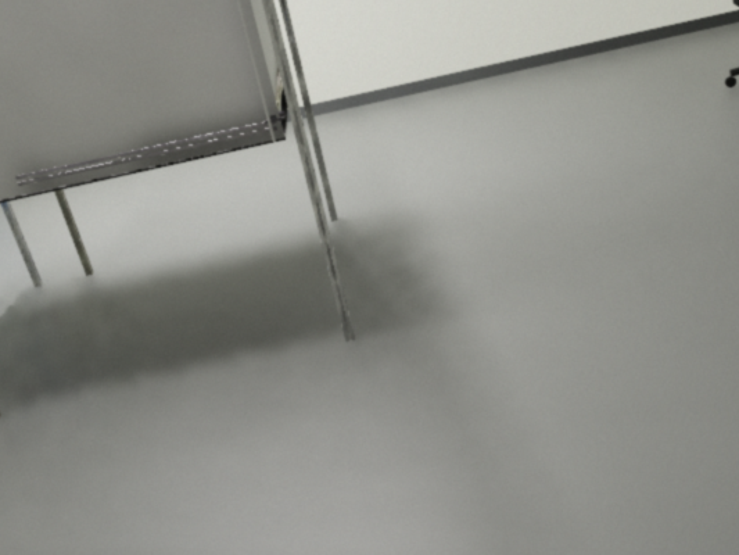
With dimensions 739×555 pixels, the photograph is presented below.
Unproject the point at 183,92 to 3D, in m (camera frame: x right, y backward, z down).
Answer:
(-0.515, -2.177, -0.512)

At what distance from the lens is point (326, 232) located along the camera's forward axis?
2352 millimetres

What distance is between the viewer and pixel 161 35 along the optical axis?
2114 millimetres

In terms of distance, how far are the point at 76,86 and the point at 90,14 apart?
197 mm

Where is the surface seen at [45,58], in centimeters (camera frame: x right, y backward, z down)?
(-87.1, -211.5, -58.6)

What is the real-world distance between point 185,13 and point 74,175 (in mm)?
563

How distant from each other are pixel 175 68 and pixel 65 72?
292mm

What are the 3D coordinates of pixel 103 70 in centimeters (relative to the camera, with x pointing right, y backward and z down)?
(-72.3, -213.7, -56.2)

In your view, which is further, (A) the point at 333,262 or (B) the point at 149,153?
(A) the point at 333,262

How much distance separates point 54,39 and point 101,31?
0.415 ft

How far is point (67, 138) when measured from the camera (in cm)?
220.3

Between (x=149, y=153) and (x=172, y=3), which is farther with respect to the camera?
(x=149, y=153)

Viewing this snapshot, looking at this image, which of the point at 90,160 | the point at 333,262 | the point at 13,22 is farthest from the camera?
the point at 333,262

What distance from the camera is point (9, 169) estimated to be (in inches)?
87.75

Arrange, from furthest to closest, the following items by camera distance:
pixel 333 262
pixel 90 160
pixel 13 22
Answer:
1. pixel 333 262
2. pixel 90 160
3. pixel 13 22

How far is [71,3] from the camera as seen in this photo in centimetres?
206.6

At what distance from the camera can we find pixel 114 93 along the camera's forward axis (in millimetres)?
2164

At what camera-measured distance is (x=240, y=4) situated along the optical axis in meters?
2.09

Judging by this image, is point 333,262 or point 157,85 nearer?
point 157,85

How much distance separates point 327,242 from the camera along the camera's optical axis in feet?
7.76

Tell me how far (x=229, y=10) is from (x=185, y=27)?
128 millimetres

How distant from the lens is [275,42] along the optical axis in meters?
2.13

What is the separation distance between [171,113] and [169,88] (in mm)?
69
